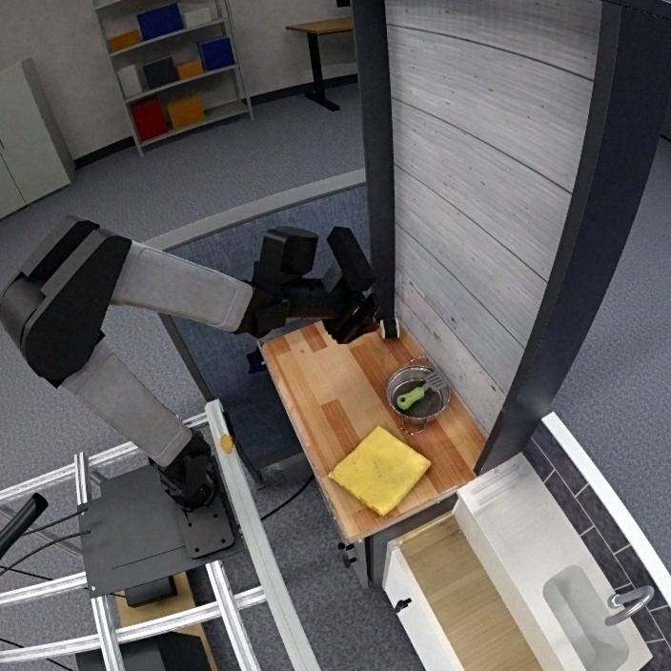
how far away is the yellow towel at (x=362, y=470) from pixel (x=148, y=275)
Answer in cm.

38.9 centimetres.

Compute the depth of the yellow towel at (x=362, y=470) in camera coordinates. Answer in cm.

57.5 centimetres.

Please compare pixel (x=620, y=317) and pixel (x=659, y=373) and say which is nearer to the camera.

Pixel (x=659, y=373).

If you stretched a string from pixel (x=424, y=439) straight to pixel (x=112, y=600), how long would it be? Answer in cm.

104.7 centimetres.

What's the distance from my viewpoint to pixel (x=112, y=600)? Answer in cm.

95.4 centimetres.

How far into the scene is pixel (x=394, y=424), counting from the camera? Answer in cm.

63.0 centimetres.

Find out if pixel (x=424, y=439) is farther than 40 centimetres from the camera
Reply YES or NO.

YES.

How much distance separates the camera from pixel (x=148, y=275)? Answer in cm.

34.5 centimetres.

